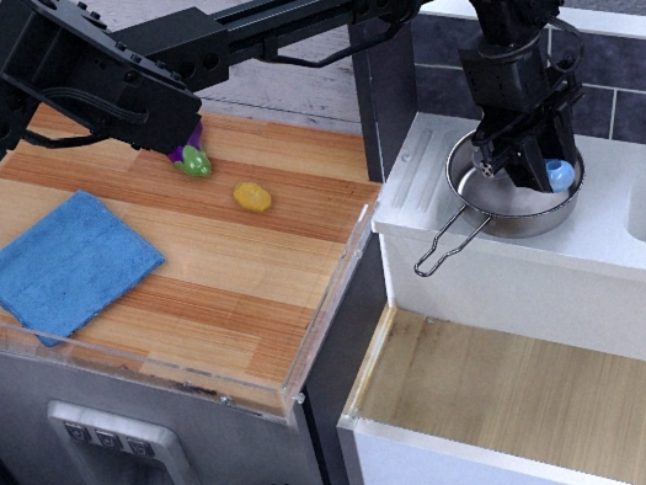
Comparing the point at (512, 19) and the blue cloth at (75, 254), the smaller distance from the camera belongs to the point at (512, 19).
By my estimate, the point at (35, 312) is 71.8 centimetres from the camera.
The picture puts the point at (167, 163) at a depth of 81.2 centimetres.
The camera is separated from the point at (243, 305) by 70.5 centimetres.
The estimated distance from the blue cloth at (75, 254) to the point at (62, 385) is 11.0 centimetres.
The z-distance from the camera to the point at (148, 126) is 43.8 centimetres.
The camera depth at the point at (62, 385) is 78.8 centimetres.
